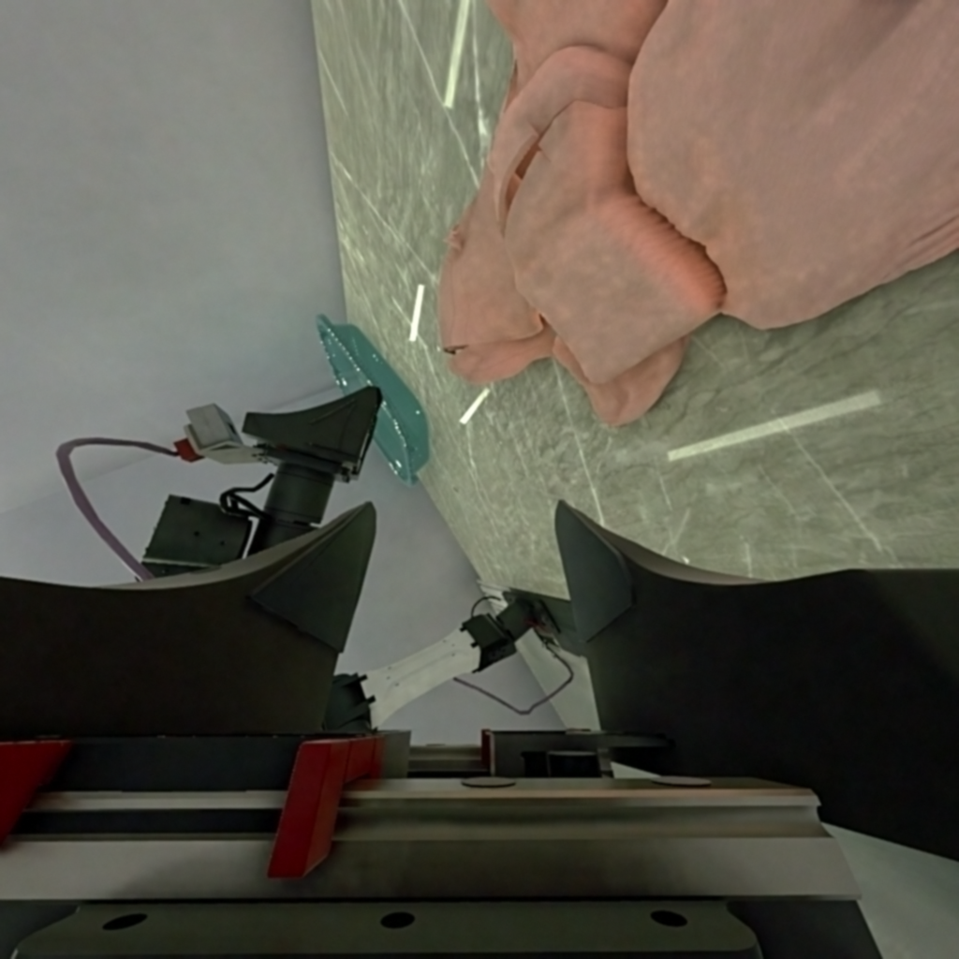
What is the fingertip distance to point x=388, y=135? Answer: 15.7 inches
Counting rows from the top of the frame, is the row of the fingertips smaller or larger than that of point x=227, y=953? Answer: Smaller
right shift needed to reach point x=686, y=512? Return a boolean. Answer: True
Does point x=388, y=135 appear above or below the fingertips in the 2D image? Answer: Above
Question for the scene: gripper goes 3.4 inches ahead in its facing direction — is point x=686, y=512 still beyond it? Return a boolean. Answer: False
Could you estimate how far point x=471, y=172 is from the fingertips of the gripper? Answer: 11.0 inches
